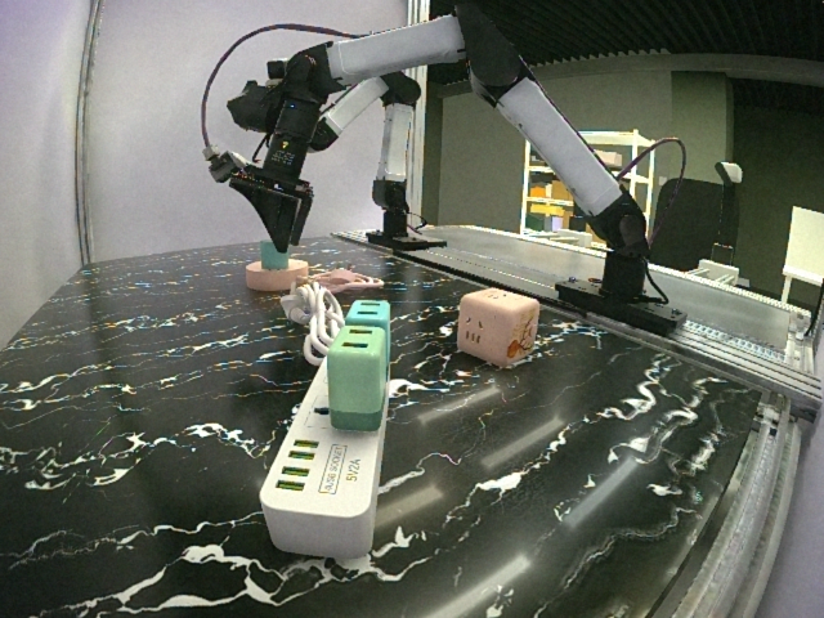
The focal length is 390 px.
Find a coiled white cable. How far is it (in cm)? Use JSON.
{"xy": [294, 310], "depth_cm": 41.6}
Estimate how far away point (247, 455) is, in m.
0.21
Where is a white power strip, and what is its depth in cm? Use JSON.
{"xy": [304, 498], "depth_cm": 14.7}
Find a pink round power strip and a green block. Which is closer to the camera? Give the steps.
Pink round power strip: pixel (296, 269), depth ≈ 56.5 cm
Green block: pixel (367, 370), depth ≈ 18.2 cm
Comparison: 18.2 < 56.5
Closer: green block
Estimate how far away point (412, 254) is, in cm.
86.4
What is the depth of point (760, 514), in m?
0.16
